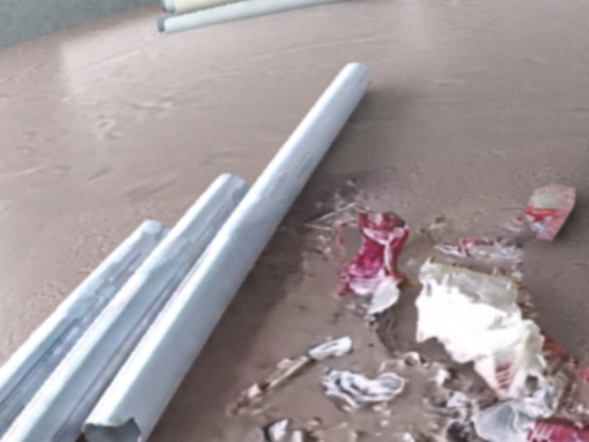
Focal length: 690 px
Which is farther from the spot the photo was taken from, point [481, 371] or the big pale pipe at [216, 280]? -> The big pale pipe at [216, 280].
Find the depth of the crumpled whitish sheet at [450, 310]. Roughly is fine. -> 102 centimeters.
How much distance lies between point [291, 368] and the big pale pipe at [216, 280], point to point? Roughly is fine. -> 22 centimeters.
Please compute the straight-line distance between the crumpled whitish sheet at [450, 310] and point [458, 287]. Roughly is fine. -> 4 centimeters.
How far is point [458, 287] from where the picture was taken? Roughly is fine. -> 104 centimeters.
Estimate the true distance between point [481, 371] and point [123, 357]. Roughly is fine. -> 57 centimeters.
